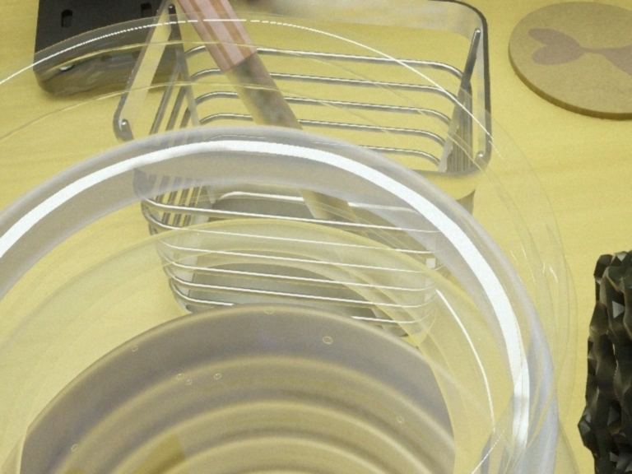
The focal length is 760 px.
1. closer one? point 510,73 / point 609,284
point 609,284
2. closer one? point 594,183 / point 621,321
point 621,321
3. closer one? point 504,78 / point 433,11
point 433,11
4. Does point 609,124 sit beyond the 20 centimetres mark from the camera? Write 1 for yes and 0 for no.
1
